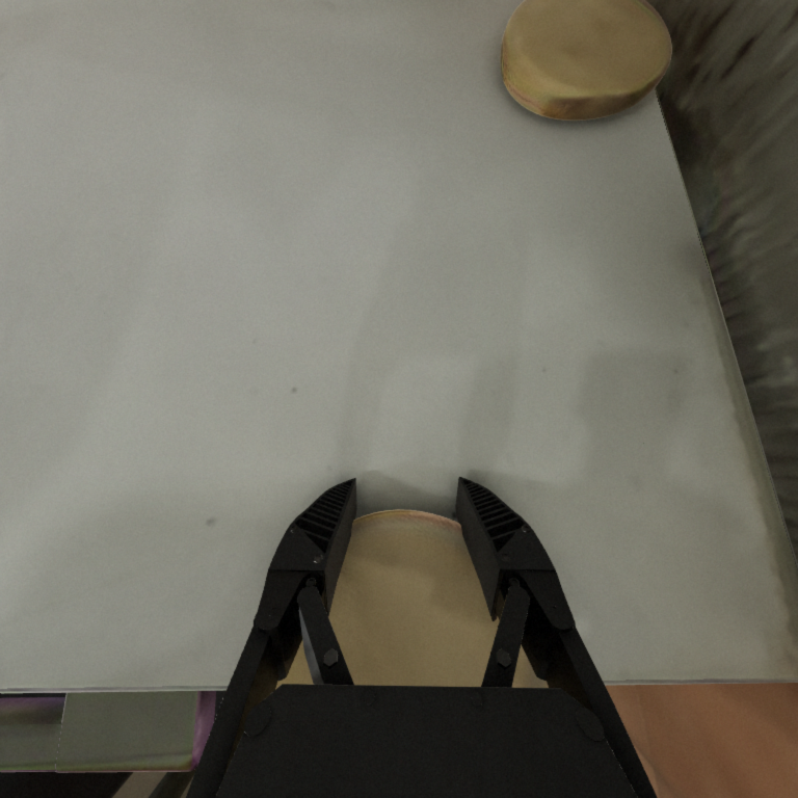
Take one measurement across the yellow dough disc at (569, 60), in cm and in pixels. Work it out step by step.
Physical size ≈ 14.4 cm
Edges: (500, 60), (670, 60)
Apparent size = 670 − 500 = 170 px
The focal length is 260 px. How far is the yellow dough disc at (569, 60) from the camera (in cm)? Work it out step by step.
Depth = focal length × physical size ÷ apparent size = 260 × 14.4 ÷ 170 = 22.0 cm
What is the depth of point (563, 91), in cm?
21.9
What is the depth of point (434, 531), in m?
0.153
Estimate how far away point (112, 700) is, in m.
0.162
